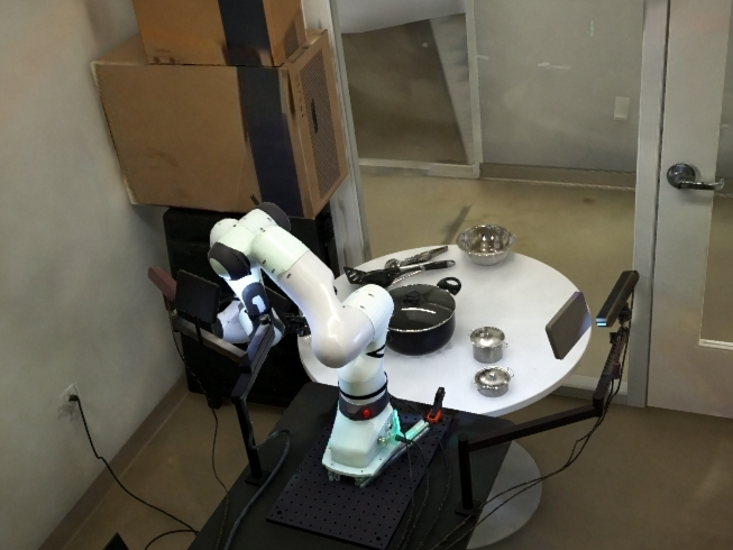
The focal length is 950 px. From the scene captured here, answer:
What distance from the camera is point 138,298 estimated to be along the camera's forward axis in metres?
3.597

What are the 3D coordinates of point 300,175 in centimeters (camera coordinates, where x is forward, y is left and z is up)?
(310.4, 21.7, 32.5)

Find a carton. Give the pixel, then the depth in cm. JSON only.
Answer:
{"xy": [287, 115], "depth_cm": 299.1}

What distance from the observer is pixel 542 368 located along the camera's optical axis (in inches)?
106.67

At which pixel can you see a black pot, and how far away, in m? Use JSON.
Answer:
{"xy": [395, 339], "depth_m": 2.784}

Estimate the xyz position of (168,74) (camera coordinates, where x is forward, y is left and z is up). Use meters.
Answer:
(3.073, 0.641, 0.650)

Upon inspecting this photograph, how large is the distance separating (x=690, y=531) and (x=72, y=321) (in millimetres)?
2180

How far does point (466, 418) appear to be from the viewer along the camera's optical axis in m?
2.429

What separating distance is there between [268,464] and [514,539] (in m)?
1.125

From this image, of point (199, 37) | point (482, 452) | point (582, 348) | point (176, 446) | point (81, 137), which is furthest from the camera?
point (176, 446)

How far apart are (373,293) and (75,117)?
149.9 cm

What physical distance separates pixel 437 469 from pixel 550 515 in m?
1.062

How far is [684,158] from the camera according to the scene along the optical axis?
117.66 inches

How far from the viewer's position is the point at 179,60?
303.0cm

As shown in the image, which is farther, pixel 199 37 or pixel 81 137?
pixel 81 137

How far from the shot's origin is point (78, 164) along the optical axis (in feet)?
10.488

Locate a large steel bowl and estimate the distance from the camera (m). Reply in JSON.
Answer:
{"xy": [487, 253], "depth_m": 3.119}

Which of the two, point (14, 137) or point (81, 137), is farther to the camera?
point (81, 137)

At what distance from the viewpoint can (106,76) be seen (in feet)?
10.408

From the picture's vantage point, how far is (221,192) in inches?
128.62
